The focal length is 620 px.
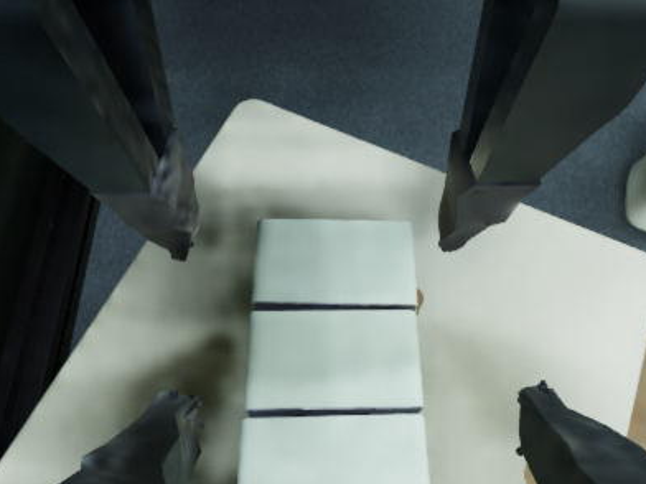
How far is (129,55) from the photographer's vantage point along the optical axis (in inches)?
5.08

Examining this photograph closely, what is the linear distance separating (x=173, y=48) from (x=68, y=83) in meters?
0.272

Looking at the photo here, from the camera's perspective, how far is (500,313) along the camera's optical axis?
6.94 inches

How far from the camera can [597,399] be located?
16.7 cm

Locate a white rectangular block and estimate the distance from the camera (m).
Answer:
[343, 483], 0.123 m

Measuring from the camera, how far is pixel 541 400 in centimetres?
11.6

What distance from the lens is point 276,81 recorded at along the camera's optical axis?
0.344 metres

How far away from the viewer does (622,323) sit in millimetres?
175

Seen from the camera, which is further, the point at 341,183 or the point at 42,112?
the point at 341,183

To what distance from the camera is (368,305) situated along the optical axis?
14.0 cm

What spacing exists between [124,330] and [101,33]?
0.272ft

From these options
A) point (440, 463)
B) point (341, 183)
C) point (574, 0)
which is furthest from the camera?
point (341, 183)

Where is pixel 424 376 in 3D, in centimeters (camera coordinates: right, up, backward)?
(2.7, -3.6, -16.9)

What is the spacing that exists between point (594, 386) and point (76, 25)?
0.494 ft

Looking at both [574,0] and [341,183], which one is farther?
[341,183]

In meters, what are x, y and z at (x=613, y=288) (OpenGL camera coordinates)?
(0.084, -0.013, -0.179)

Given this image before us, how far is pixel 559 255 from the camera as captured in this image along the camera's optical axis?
0.184 metres
